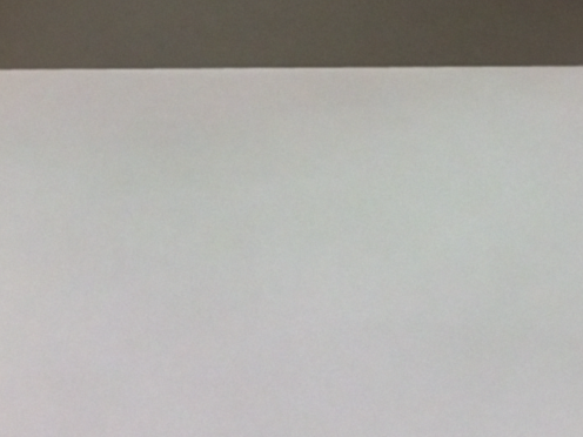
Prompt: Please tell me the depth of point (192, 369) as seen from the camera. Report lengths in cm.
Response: 34.4 cm from the camera.

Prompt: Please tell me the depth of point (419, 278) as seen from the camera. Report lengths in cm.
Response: 35.7 cm from the camera.

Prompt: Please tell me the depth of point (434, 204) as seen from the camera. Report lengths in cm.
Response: 37.0 cm from the camera.

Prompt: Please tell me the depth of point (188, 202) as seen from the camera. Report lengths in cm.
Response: 37.3 cm from the camera.

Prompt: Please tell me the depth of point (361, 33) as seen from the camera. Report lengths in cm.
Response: 124.2 cm from the camera.

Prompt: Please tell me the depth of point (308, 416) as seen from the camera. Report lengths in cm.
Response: 33.6 cm from the camera.

